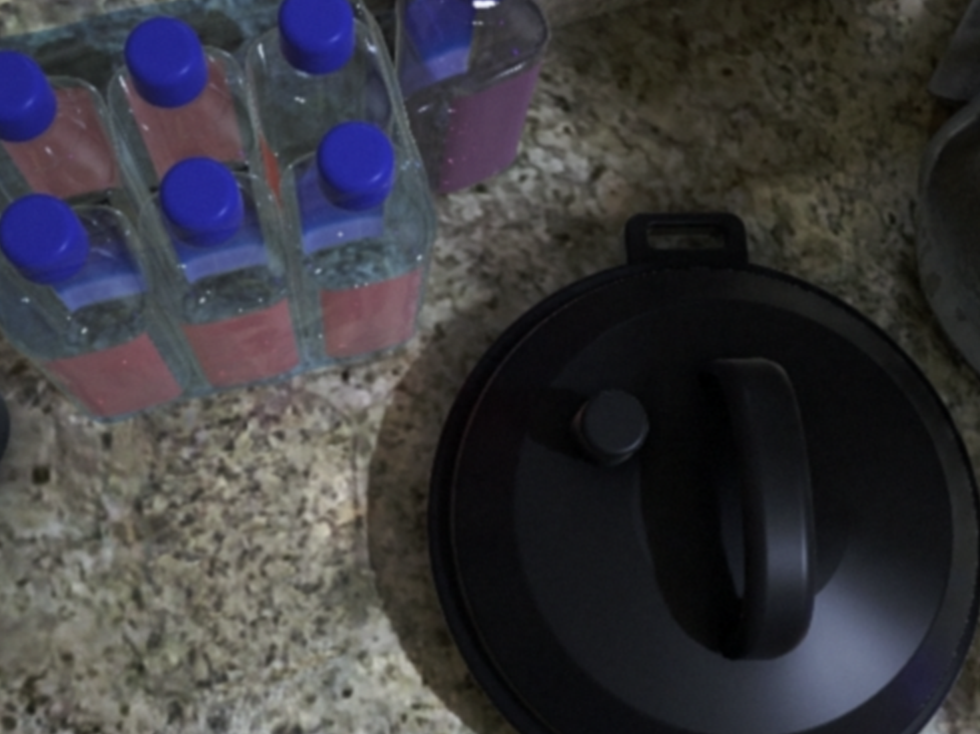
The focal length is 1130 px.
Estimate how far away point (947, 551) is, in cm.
51.9
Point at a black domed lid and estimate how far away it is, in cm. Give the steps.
Position in the image: (729, 573)
Endpoints: (493, 342), (920, 731)
Size in pixels = sqrt((920 - 493)^2 + (731 - 342)^2) = 578 px
Real size: about 27.1 cm
Distance = focal length * real size / size in pixels = 1130 * 27.1 / 578 = 53.0 cm
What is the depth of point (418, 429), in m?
0.600
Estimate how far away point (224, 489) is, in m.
0.588
